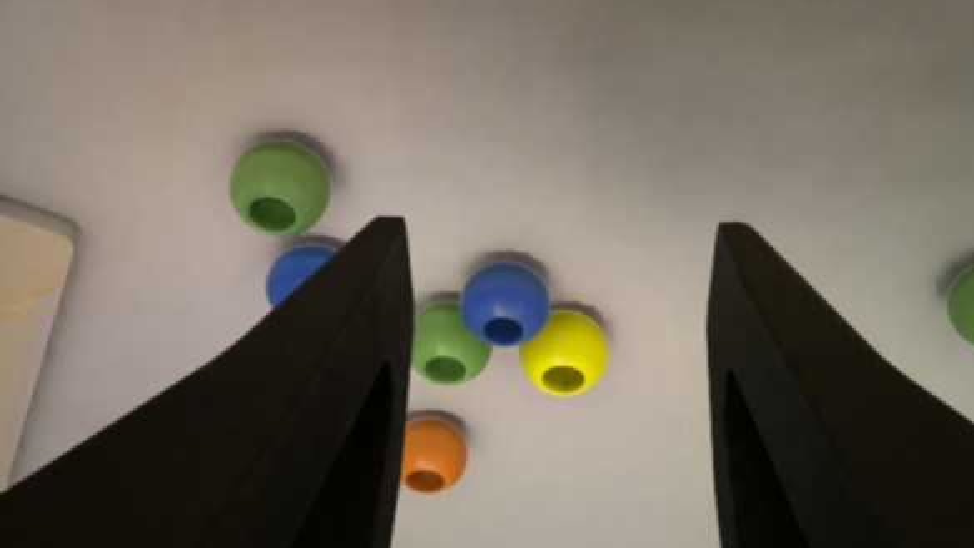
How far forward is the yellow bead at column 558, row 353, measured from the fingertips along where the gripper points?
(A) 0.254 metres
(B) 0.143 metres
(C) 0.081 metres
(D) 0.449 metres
C
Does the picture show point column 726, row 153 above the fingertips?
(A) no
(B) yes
B
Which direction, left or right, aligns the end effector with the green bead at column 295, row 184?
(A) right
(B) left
B
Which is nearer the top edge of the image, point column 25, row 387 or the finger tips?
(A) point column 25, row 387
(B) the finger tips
B
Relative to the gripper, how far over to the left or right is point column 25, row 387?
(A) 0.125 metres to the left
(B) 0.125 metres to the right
A
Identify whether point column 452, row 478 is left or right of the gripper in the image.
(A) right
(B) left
B
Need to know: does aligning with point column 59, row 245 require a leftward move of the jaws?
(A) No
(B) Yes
B
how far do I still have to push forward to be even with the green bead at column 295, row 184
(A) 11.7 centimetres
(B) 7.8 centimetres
B
